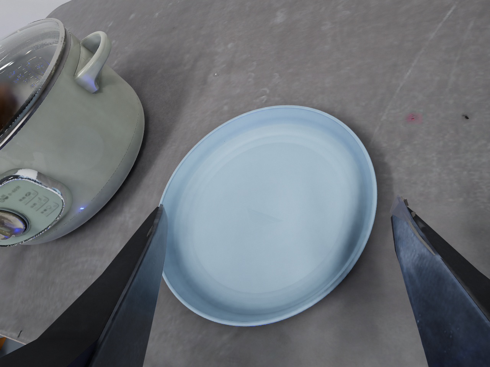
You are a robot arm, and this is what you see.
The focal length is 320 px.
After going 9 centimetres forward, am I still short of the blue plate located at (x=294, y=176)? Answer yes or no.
Yes
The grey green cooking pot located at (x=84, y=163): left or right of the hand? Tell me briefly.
Left, that's it.
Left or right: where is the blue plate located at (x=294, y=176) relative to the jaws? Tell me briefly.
The blue plate located at (x=294, y=176)? right.
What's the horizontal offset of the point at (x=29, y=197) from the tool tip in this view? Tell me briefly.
That's 21.4 centimetres left.
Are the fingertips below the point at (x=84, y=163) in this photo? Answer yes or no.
Yes.
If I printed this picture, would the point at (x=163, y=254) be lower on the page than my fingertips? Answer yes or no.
Yes.
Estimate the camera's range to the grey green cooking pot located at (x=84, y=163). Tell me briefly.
Approximately 32.6 centimetres.
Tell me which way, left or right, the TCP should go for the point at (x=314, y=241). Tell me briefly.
Should be right.
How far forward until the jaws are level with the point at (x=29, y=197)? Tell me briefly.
About 11.7 centimetres, forward only.
